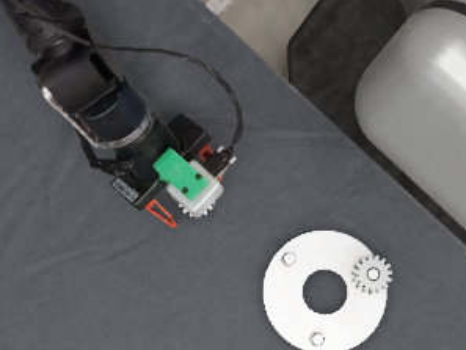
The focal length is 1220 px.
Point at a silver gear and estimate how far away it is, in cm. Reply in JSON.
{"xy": [371, 259], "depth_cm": 133.6}
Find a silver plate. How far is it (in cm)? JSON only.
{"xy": [295, 330], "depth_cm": 135.5}
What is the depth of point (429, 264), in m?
1.37
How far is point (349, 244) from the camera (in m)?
1.36
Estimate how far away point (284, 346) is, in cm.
136.2
